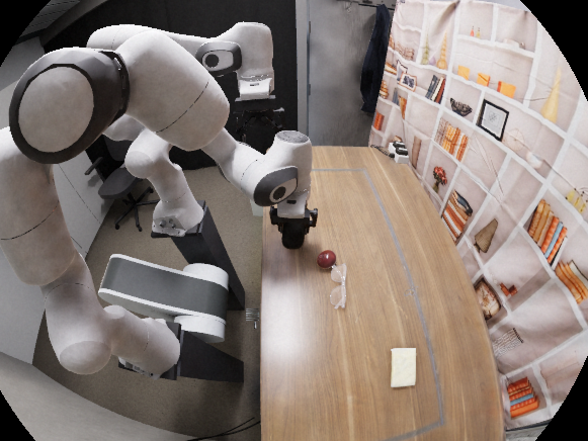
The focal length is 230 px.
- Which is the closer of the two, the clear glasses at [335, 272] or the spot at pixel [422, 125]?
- The clear glasses at [335, 272]
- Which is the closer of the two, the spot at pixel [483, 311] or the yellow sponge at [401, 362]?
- The yellow sponge at [401, 362]
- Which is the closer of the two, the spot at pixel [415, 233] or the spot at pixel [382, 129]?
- The spot at pixel [415, 233]
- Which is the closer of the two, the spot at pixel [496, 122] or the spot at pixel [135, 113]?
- The spot at pixel [135, 113]
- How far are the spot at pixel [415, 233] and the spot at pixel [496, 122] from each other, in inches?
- 19.7in
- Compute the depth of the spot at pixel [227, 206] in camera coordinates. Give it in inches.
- 82.2in
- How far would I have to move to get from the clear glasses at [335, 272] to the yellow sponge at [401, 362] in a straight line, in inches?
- 12.9in
